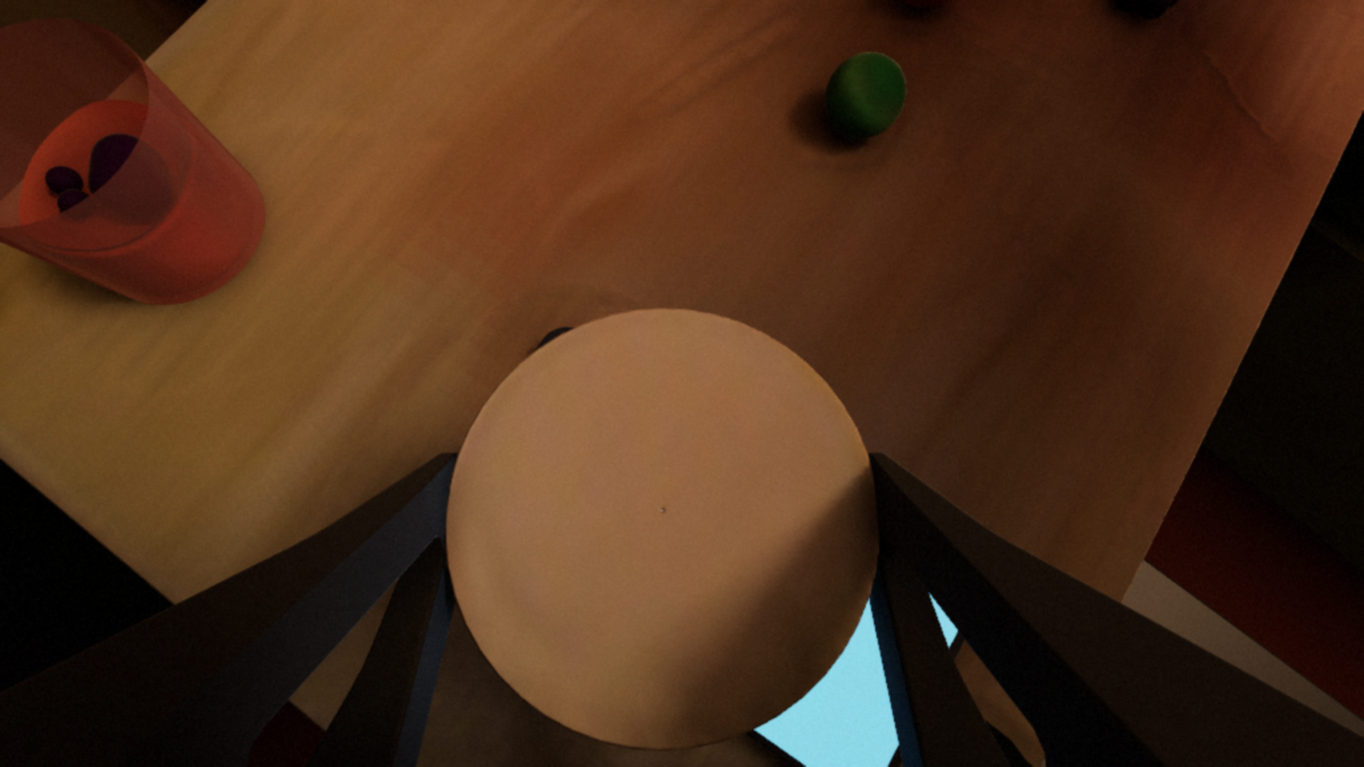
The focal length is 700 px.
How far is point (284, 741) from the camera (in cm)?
82.3
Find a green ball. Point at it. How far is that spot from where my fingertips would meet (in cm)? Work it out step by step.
Where the fingertips would meet: pixel (663, 480), depth ≈ 12.4 cm
Green ball: pixel (863, 95), depth ≈ 23.7 cm
Forward = object depth - fingertip depth = 23.7 - 12.4 = 11.3 cm
Right of the fingertips ≈ 6.5 cm
Down from the fingertips ≈ -11.4 cm
Straight-line distance = √(forward² + right² + down²) = √(11.3² + 6.5² + (-11.4)²) = 17.3 cm
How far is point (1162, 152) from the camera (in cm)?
26.0
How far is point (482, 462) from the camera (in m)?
0.116
